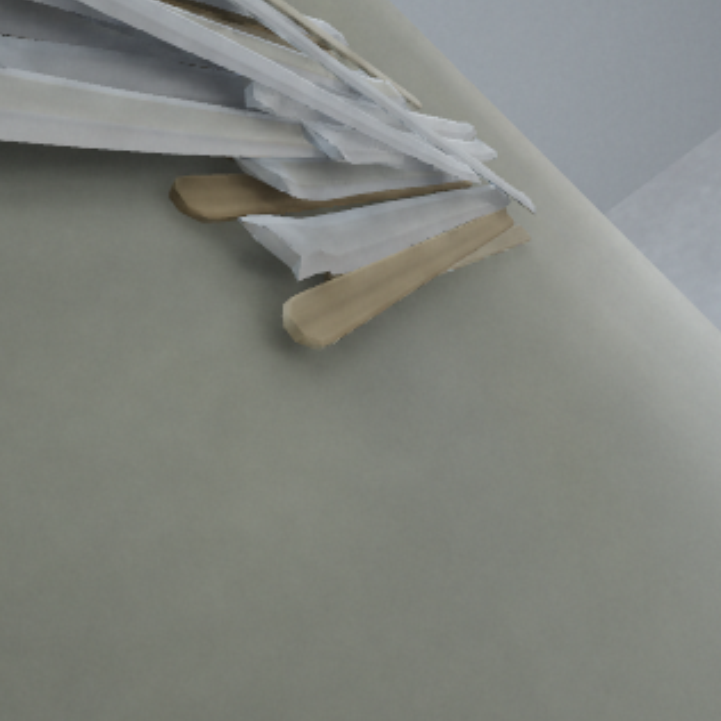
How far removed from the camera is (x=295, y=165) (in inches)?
3.01

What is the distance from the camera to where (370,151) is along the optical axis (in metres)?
0.093

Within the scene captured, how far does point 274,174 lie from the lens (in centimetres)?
6.6

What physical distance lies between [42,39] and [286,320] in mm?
41

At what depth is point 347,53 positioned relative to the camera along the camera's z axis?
12.9cm

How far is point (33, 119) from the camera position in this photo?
40 mm

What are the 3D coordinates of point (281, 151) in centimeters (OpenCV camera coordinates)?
(-1.2, -3.3, 7.2)

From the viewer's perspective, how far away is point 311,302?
0.062 metres

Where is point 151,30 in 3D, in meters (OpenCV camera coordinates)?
(-0.025, -0.042, 0.055)

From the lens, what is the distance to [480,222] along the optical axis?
0.462 feet

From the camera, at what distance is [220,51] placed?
6.4 centimetres

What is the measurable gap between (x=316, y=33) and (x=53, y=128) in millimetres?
103

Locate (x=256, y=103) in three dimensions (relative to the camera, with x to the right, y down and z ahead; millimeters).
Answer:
(-15, -40, 69)

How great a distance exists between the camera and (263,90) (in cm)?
7.1
